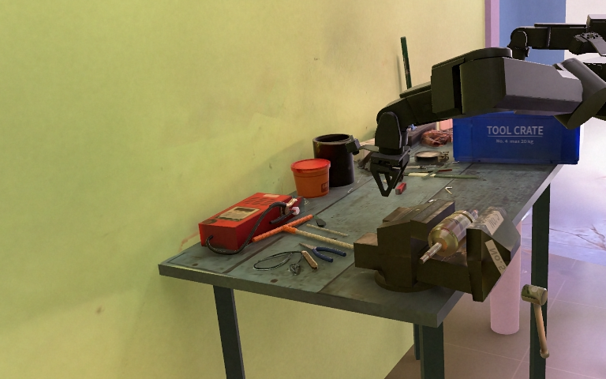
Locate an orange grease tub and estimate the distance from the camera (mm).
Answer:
[303, 183], 1833 mm

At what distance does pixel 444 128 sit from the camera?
2.55 m

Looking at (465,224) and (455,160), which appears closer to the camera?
(465,224)

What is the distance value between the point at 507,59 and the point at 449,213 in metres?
0.31

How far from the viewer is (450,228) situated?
109.8 cm

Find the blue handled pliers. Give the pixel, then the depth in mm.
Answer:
(327,249), 1447 mm

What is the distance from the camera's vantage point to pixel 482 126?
2003 mm

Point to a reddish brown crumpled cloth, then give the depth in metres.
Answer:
(427, 136), 2.329 metres

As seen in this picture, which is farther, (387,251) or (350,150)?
(350,150)

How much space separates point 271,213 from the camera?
1.61 m

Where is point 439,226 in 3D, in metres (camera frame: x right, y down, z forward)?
(0.240, 0.065, 1.108)

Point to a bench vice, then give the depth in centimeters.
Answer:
[401,247], 117.5 centimeters

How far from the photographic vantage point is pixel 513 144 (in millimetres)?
1979

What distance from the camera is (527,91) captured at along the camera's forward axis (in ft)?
3.65

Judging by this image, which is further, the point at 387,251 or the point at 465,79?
the point at 387,251

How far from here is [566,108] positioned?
1.26 metres

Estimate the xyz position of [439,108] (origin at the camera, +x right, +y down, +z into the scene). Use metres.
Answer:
(0.259, -0.154, 1.196)

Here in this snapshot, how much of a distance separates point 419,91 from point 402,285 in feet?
1.29

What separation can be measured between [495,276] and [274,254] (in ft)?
1.74

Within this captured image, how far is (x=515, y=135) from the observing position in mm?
1967

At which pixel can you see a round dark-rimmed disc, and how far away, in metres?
(433, 159), 2.055 metres

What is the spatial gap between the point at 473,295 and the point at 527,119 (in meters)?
0.97
